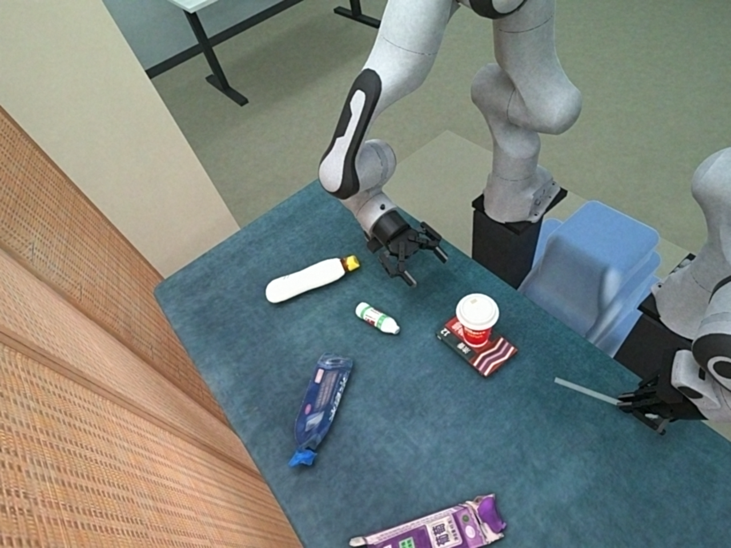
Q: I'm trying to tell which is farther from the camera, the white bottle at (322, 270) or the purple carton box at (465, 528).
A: white bottle
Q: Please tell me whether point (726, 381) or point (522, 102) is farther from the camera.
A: point (522, 102)
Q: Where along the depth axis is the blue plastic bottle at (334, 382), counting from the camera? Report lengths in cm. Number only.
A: 93.5
